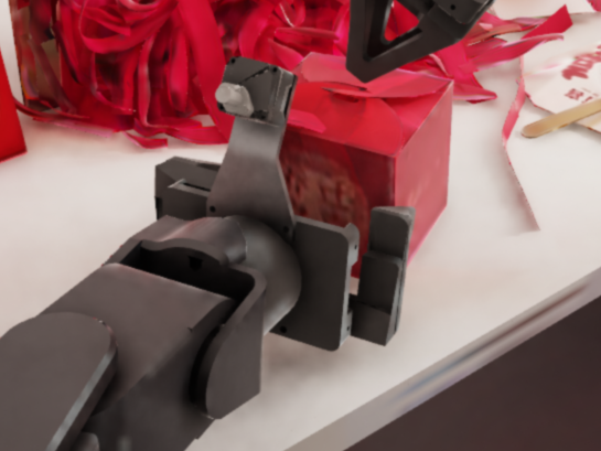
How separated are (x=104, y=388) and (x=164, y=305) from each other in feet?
0.18

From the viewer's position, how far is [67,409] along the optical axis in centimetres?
29.7

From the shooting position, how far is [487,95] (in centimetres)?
69.0

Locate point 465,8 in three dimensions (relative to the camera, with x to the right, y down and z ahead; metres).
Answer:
(0.073, -0.096, 0.403)

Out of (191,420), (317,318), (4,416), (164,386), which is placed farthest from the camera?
(317,318)

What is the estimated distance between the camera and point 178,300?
36.9 cm

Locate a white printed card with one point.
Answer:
(575, 78)

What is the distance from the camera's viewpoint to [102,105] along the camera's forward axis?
68.6 centimetres

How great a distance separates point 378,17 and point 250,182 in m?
0.13

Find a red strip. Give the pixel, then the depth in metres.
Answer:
(508, 120), 0.655 metres

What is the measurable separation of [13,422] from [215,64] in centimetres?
41.1

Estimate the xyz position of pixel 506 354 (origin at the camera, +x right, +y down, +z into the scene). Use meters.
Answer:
(0.343, 0.215, 1.516)

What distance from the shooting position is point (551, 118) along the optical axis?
0.66 meters

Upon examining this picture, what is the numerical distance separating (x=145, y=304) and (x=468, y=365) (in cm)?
20.3

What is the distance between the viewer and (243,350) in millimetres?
380

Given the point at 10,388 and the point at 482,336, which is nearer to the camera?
the point at 10,388

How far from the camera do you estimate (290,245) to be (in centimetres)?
43.9

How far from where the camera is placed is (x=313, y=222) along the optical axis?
43.2 cm

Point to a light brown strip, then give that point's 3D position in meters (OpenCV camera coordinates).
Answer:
(575, 115), at (0.199, -0.080, 0.658)

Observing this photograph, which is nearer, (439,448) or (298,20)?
(298,20)
